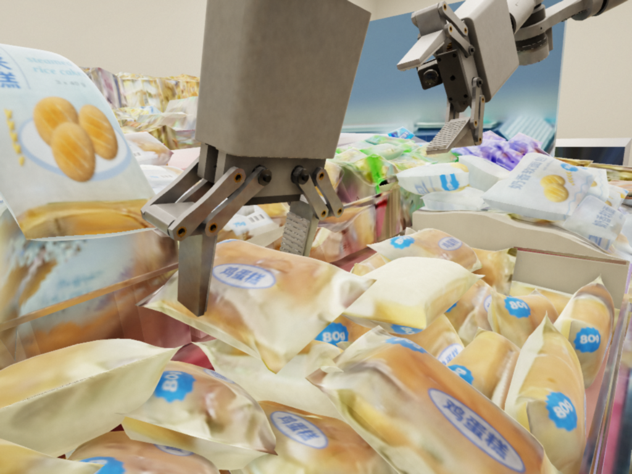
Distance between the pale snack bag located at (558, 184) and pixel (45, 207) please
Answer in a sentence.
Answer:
The distance from the pale snack bag located at (558, 184) to pixel (45, 207) is 556mm.
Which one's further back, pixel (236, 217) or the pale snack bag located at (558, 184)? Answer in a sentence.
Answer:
Out of pixel (236, 217) and the pale snack bag located at (558, 184), the one further from the camera is the pale snack bag located at (558, 184).
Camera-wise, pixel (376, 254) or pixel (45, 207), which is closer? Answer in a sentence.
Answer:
Of pixel (376, 254) and pixel (45, 207), the one in front from the camera's view is pixel (45, 207).
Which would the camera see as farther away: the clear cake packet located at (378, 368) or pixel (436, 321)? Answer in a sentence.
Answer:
Between the clear cake packet located at (378, 368) and pixel (436, 321), the one lying at greater depth is pixel (436, 321).
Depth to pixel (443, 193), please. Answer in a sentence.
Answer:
The camera is separated from pixel (443, 193) by 606mm.
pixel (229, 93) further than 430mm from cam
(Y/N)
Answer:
N
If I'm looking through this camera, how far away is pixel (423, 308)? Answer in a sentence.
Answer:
In camera coordinates, pixel (423, 308) has a depth of 324mm.
